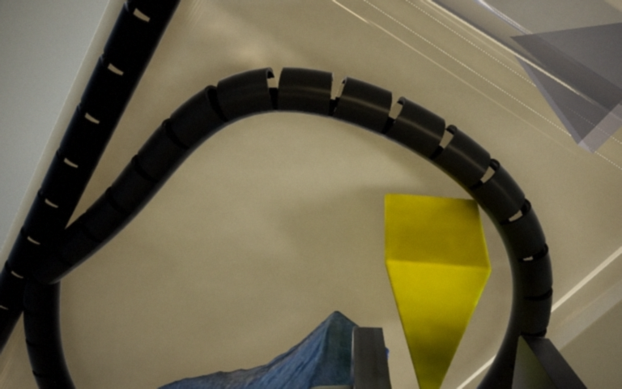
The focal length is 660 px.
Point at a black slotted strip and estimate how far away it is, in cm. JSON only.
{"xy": [76, 143], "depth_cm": 16.5}
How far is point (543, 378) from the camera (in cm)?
14.2
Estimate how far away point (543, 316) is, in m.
0.182
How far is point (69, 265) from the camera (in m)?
0.188
